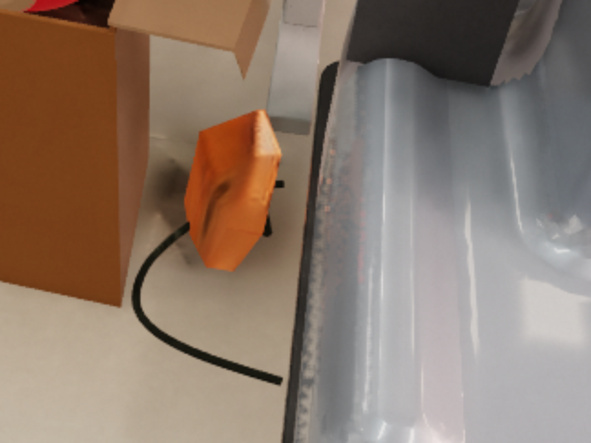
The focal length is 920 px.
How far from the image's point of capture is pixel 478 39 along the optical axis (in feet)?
2.878

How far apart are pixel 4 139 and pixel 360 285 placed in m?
0.443

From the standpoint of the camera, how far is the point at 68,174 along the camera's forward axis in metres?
0.957

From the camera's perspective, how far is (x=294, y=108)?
1368mm

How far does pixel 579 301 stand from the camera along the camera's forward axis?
2.409 feet

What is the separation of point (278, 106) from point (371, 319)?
0.738m

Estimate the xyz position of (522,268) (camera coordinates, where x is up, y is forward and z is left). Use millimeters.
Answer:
(-39, 752, -181)

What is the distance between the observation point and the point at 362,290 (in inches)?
27.48

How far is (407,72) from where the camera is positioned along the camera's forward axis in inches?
35.13

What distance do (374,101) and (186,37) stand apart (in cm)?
18.2

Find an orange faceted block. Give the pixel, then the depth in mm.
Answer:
(252, 150), 1106 mm

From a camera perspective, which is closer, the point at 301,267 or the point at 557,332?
the point at 557,332

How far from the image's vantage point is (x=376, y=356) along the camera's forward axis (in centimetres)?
64.8

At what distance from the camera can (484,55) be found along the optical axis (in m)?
0.888

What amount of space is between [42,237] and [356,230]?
17.40 inches

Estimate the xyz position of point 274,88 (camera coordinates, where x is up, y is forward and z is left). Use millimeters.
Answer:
(200, 1396, 33)

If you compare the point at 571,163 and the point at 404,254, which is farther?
the point at 571,163
